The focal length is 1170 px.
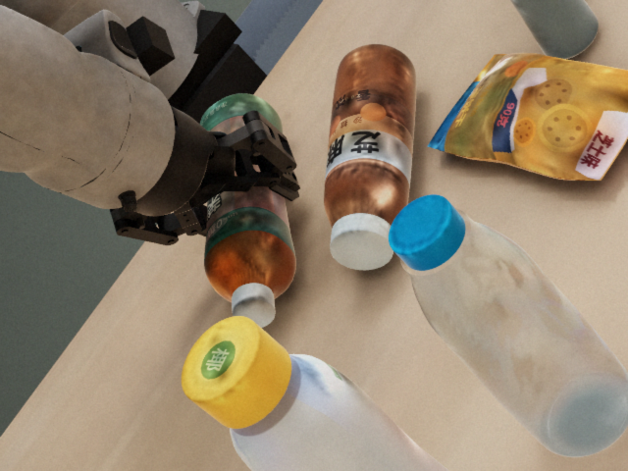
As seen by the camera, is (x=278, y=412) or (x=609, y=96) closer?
(x=278, y=412)

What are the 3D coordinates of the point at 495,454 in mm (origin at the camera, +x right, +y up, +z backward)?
(100, -122, -649)

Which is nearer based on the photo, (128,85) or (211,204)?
(128,85)

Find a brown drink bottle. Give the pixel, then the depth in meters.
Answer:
(384, 153), 0.797 meters

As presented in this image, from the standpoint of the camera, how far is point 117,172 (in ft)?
2.333

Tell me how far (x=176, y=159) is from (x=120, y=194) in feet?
0.152

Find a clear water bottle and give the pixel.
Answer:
(486, 288)

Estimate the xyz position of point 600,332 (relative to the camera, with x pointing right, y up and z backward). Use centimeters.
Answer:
(16.0, -5.4, -65.6)

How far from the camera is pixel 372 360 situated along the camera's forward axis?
753 millimetres

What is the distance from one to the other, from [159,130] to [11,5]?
11.5 centimetres

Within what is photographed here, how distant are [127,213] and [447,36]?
288mm

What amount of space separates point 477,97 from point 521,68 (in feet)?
0.120

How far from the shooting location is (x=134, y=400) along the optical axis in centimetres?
88.2

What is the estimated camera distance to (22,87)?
2.064 ft

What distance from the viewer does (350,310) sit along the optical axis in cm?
79.4

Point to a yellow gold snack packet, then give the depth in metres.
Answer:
[581,138], 0.725 metres

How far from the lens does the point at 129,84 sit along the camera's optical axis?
0.713 metres

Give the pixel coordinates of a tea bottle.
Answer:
(238,222)

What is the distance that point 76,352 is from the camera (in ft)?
3.187

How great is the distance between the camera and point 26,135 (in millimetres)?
647

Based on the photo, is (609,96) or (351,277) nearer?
(609,96)
